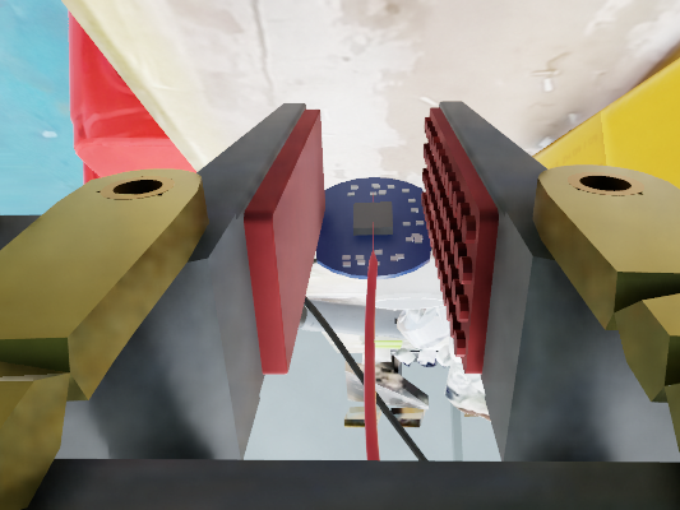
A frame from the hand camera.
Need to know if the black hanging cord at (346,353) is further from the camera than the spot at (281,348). yes
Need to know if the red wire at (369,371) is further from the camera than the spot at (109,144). no
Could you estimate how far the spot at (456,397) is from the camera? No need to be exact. 136 centimetres
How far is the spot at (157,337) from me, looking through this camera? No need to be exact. 5 centimetres
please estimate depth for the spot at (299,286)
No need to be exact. 7 centimetres
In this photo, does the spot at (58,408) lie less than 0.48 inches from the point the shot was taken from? no
